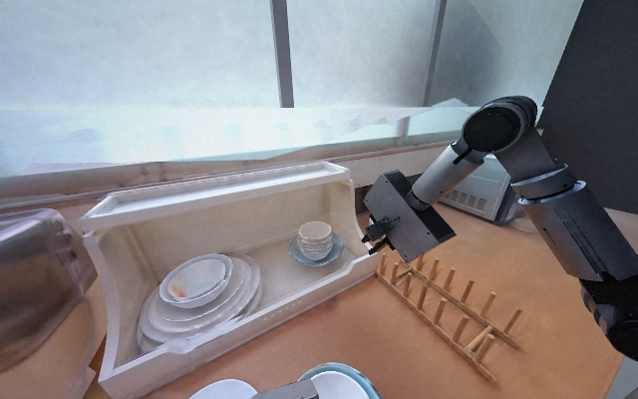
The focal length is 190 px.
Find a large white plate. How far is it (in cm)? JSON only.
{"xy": [256, 277], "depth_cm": 48.5}
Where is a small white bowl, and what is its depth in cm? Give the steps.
Position in the image: (321, 233)
Endpoints: (298, 232), (330, 232)
Size in the image = 330 - 298 = 32 px
Real size ≈ 9.7 cm
Distance from the camera = focal length * real size / size in the image = 190 * 9.7 / 32 = 57.6 cm
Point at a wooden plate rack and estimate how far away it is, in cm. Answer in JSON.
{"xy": [483, 346], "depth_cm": 31.8}
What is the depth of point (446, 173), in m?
0.239
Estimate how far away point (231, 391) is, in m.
0.309
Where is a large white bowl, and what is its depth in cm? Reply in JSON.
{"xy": [164, 289], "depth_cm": 40.8}
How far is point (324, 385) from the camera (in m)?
0.287
